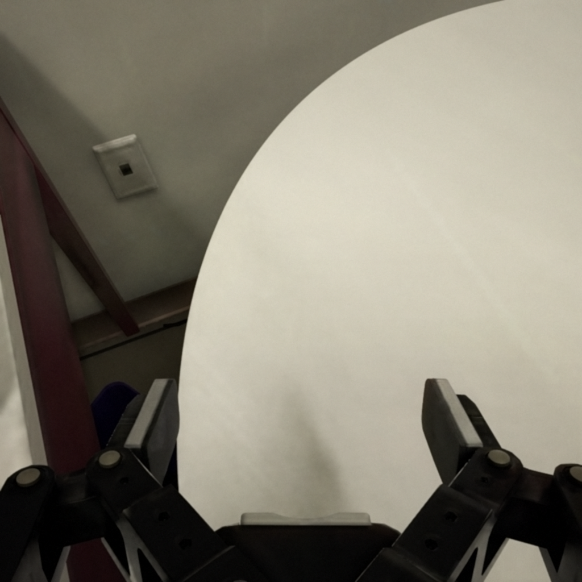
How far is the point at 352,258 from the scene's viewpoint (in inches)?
14.82

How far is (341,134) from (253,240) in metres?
0.14

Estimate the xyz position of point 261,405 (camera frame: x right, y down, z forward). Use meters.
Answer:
(-0.019, 0.072, 0.318)

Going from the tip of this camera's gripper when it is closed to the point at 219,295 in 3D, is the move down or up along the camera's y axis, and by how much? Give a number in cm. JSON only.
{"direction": "up", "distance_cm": 3.0}

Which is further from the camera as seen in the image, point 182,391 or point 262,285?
point 262,285

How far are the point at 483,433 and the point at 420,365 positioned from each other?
18.6cm

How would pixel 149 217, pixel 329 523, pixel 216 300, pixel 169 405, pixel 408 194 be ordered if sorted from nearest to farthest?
pixel 329 523, pixel 169 405, pixel 216 300, pixel 408 194, pixel 149 217

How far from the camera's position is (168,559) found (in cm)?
9.8

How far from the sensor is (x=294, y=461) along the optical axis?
299 mm

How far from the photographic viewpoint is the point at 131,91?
0.72 m

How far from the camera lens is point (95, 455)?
0.13 m

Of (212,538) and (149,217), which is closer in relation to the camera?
(212,538)

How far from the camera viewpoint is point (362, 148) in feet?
1.44

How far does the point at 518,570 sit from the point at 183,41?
707 millimetres

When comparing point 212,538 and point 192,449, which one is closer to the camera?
point 212,538

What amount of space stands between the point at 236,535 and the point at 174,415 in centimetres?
6.6

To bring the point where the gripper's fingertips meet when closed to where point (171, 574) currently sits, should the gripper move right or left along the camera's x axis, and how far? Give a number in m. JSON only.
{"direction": "left", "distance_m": 0.026}

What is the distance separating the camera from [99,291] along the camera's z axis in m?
0.97

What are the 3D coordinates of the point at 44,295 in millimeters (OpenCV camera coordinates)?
(-236, 4, 481)

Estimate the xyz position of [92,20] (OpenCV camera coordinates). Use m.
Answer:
(-0.246, -0.337, 0.625)

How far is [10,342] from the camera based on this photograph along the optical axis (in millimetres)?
346

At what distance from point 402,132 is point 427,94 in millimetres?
60

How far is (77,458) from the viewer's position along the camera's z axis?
1.293ft

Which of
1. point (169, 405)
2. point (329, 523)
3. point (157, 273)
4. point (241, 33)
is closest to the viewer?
point (329, 523)

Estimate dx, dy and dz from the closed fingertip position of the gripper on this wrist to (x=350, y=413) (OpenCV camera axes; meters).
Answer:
(0.034, 0.043, 0.126)

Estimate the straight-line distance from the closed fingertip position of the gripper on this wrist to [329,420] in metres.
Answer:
0.13

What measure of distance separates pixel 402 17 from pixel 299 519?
0.88 m
